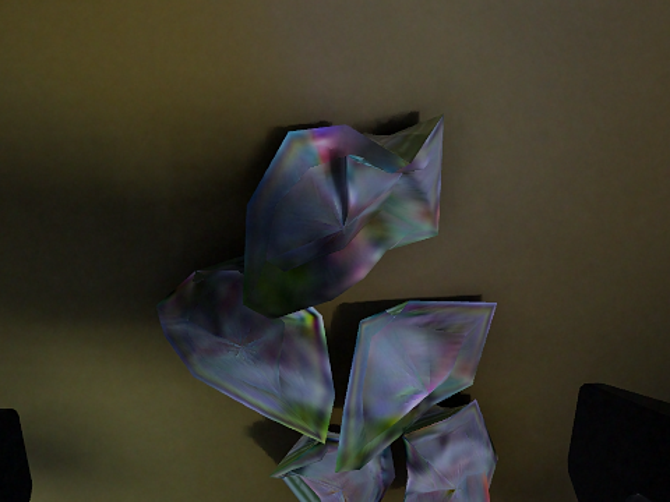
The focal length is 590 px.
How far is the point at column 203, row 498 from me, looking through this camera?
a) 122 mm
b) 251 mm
b) 251 mm
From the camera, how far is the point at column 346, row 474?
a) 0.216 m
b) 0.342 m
a) 0.216 m
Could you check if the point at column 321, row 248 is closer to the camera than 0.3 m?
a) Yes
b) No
a) Yes
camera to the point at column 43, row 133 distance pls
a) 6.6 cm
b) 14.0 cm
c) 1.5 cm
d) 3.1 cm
b) 14.0 cm
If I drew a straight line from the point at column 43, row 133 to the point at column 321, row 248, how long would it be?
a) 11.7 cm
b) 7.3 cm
b) 7.3 cm
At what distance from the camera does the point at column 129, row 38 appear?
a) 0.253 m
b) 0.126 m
b) 0.126 m
